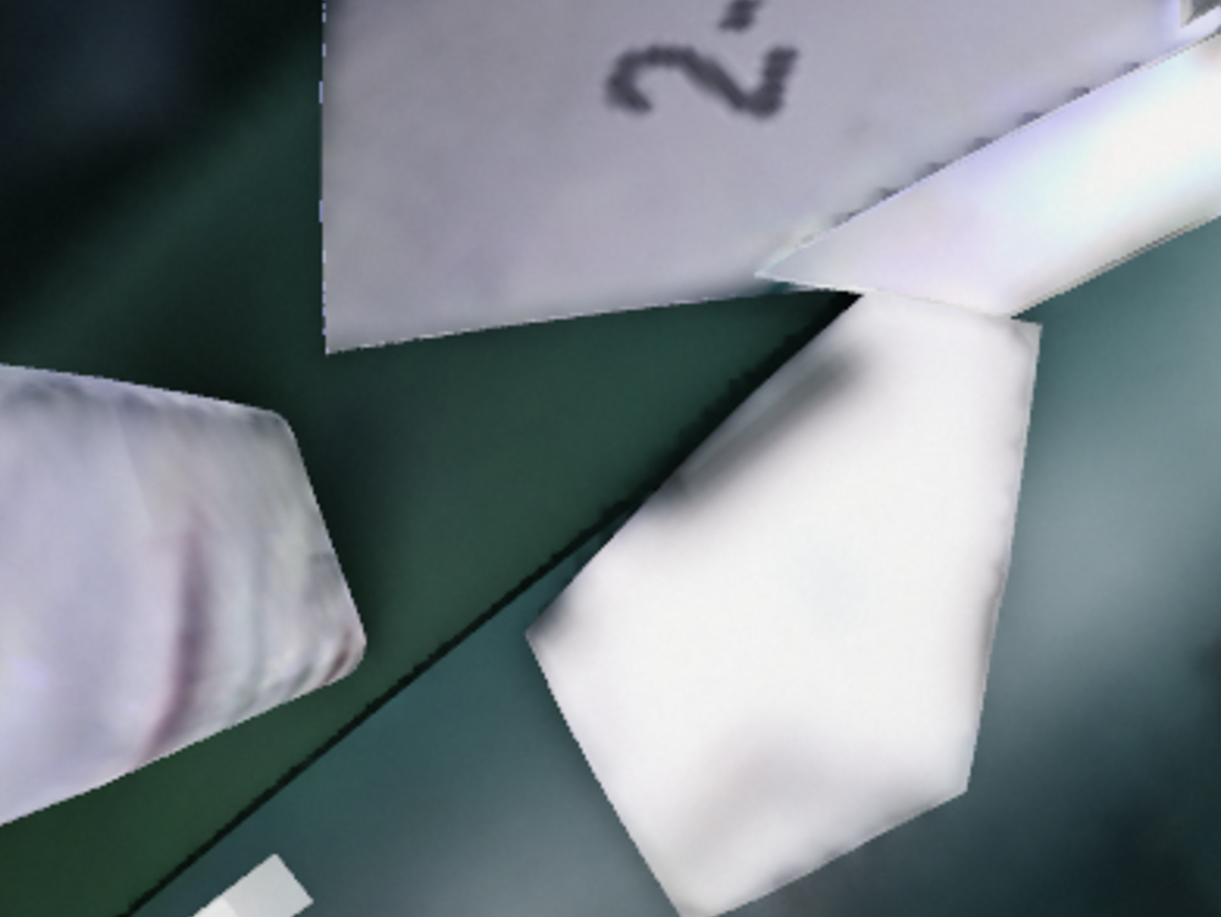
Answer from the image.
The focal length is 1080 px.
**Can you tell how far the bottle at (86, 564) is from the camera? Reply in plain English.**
It's 0.10 m away.

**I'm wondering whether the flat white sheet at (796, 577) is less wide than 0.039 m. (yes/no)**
no

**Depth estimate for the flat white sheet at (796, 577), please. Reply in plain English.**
Maybe 0.16 m.

